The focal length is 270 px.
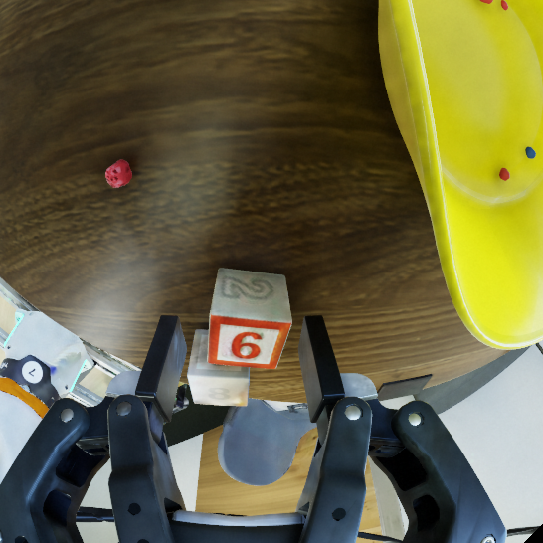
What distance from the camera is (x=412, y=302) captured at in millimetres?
139

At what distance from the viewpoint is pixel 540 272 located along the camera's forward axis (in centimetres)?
7.8

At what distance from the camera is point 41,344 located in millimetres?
320

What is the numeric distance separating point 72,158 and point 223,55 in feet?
0.234

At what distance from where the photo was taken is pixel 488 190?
9.8 cm

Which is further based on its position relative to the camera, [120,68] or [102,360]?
[102,360]

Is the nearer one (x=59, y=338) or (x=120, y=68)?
(x=120, y=68)

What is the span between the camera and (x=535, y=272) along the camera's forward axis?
0.079m

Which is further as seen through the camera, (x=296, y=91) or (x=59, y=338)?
(x=59, y=338)

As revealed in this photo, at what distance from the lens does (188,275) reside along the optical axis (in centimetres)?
11.8

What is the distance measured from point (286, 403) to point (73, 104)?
56.33 inches

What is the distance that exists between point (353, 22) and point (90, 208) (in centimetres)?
12.7

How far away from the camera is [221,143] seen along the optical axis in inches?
3.44

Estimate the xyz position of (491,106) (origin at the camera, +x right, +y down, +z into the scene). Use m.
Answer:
(0.099, -0.069, 0.076)

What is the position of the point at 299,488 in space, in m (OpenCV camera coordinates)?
(0.219, 1.442, 1.411)

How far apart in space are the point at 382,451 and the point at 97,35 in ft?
0.563

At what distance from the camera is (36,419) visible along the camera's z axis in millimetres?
254
